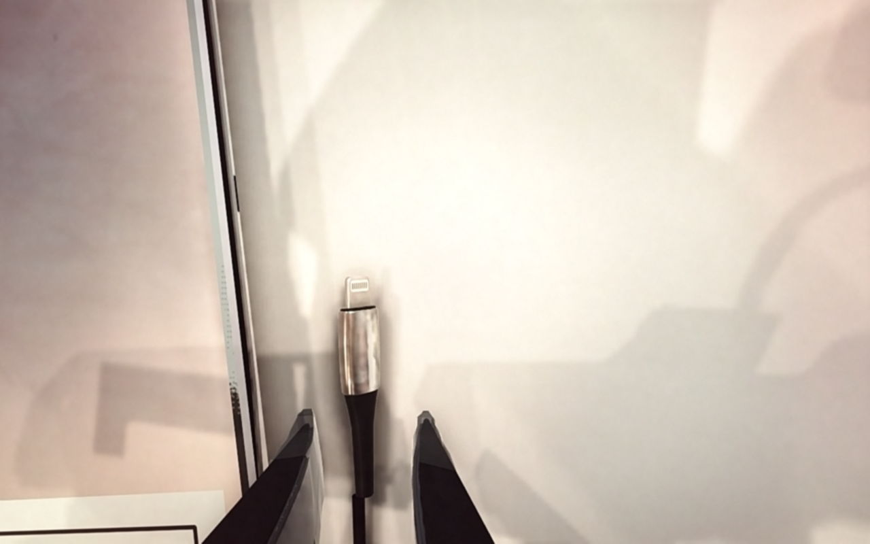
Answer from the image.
Please state the horizontal and vertical adjustment that aligns the gripper's axis with the charging plug. In mm, please.
Answer: 2 left, then 1 up
Is the closest approach of the TCP's axis to the point at <47, 447> within 50 mm?
Answer: nope
Measure the sideways offset of the point at <58, 201> from the jaws. In mm, please.
Answer: 70 left
How far must the fingertips go to be at the point at <191, 3>? In mm, please. Digits only.
Answer: 101
Along the approach vector, what's the offset from the TCP to the charging plug? In mm, please. Digits only.
Answer: 16
